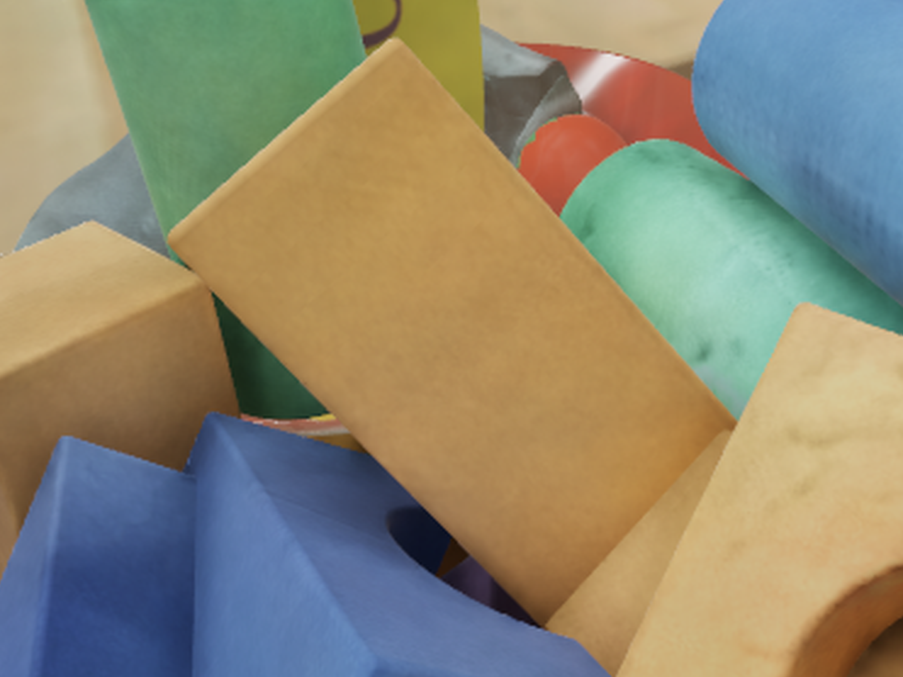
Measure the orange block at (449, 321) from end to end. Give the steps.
Actual size: about 6.7 cm
Edge pixels: (279, 136), (635, 524)
Size in the image = sqrt((635 - 279)^2 + (524 - 136)^2) = 527 px
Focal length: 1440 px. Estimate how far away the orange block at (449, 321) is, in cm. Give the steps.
Depth = focal length * actual size / size in the image = 1440 * 6.7 / 527 = 18.3 cm
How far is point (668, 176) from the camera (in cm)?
23.6
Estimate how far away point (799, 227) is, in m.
0.219
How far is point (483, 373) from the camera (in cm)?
17.9
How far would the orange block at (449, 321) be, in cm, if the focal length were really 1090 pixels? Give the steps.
Depth = focal length * actual size / size in the image = 1090 * 6.7 / 527 = 13.9 cm
